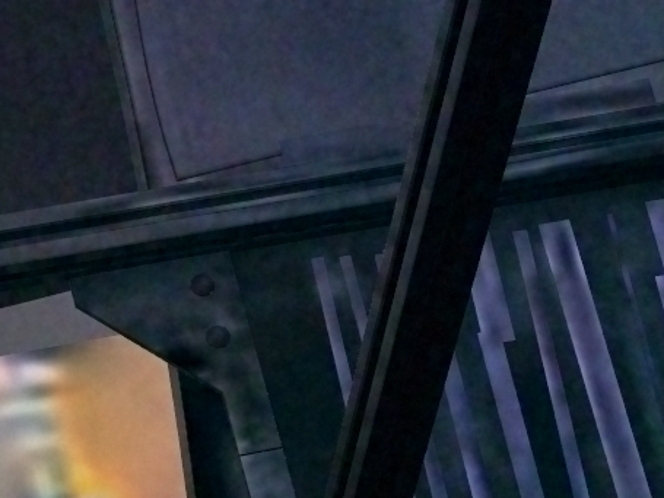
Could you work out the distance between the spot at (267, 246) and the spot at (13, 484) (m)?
about 0.22 m
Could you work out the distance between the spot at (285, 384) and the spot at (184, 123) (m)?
about 0.10 m
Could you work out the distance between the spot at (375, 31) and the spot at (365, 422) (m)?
about 0.34 m
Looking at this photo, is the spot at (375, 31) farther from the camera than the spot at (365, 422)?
yes
